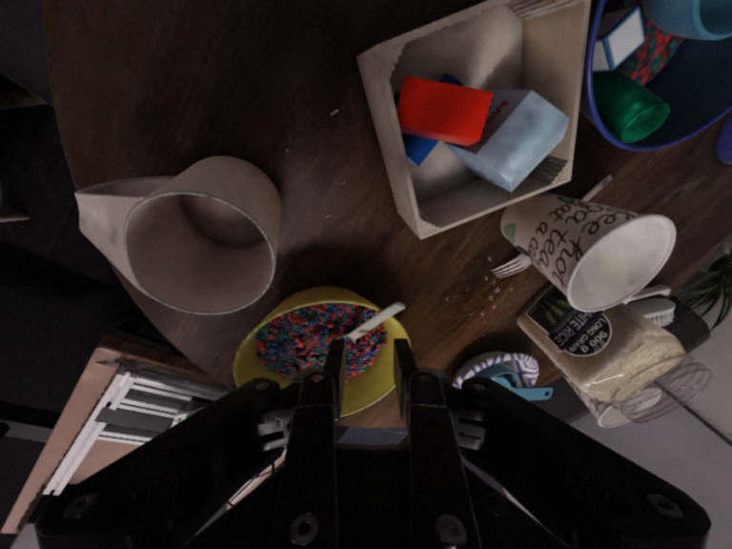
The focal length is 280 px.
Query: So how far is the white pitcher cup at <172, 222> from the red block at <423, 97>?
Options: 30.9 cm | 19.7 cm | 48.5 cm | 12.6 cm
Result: 19.7 cm
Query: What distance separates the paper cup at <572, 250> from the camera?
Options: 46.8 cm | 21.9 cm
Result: 21.9 cm
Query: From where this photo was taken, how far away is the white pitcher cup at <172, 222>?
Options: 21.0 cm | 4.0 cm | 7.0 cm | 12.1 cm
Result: 21.0 cm
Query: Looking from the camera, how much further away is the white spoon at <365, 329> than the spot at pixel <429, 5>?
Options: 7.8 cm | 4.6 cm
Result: 7.8 cm
